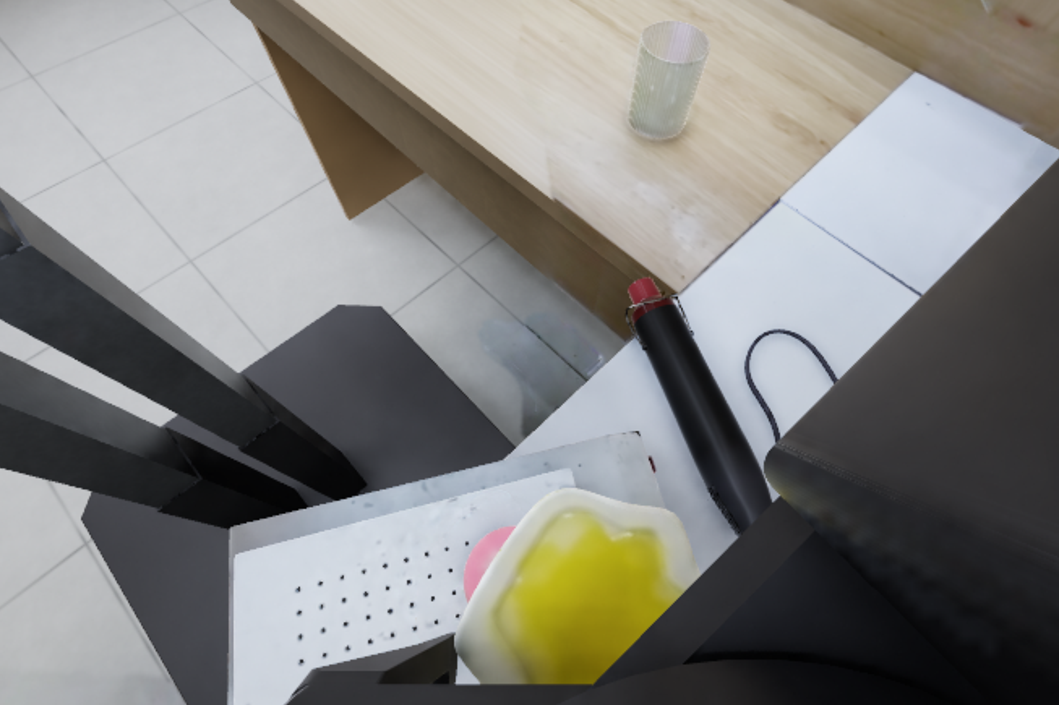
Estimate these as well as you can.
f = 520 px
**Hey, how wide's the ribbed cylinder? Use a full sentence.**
To fit around the ribbed cylinder, the fingers should spread 7 cm.

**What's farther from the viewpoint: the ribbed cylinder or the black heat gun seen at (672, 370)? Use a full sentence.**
Of the ribbed cylinder and the black heat gun seen at (672, 370), the more distant from the viewpoint is the ribbed cylinder.

